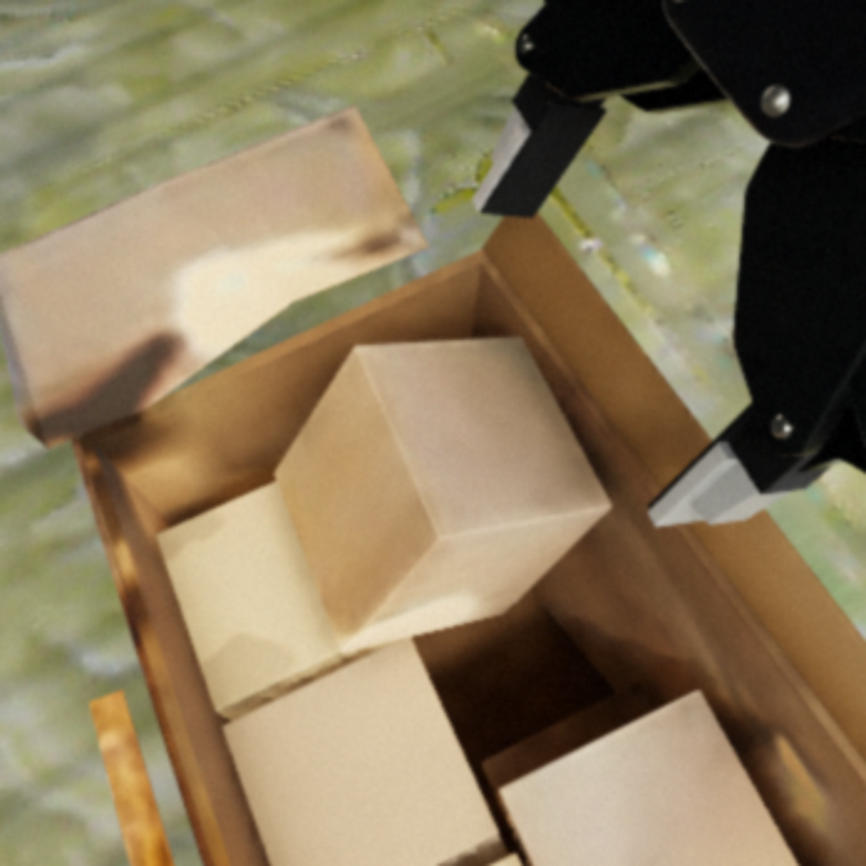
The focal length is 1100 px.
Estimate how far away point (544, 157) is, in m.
0.27
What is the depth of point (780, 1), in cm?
18.2
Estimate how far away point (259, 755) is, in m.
0.29
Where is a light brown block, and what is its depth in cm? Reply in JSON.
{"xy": [405, 462], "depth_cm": 26.6}
